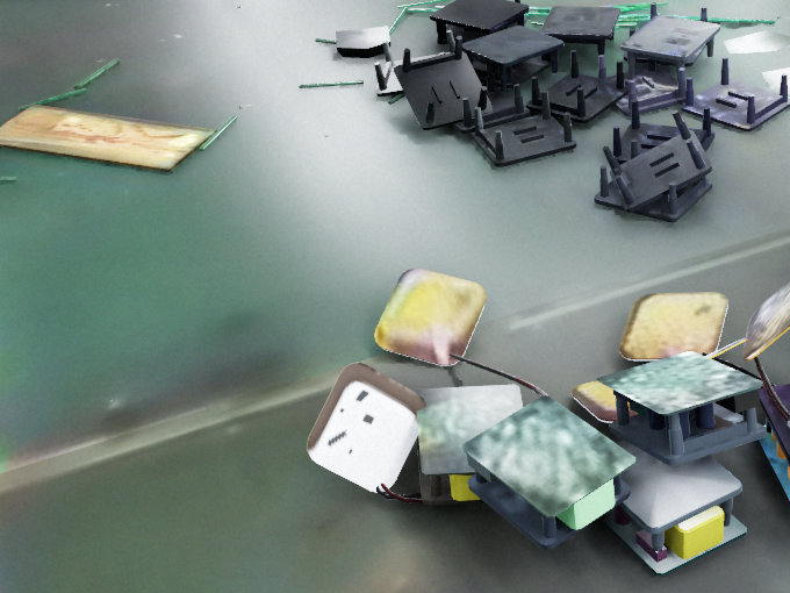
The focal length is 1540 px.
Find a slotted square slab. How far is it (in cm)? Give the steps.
Position in the image: (504, 143)
Opposite edges: (474, 140), (570, 117)
Apparent size = √((570 - 474)² + (140 - 117)²) = 99 px
True size ≈ 5.1 cm
Distance from the camera = focal length × true size / apparent size = 1540 × 5.1 / 99 = 79.3 cm
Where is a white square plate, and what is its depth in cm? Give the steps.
Position in the image: (383, 415)
Opposite edges: (403, 502), (420, 388)
Apparent size = √((420 - 403)² + (502 - 388)²) = 115 px
True size ≈ 4.4 cm
Distance from the camera = focal length × true size / apparent size = 1540 × 4.4 / 115 = 58.9 cm
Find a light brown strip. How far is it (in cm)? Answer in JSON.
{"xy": [69, 133], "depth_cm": 83.0}
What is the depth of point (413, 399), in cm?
55.9
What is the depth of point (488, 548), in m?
0.532
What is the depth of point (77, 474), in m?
0.588
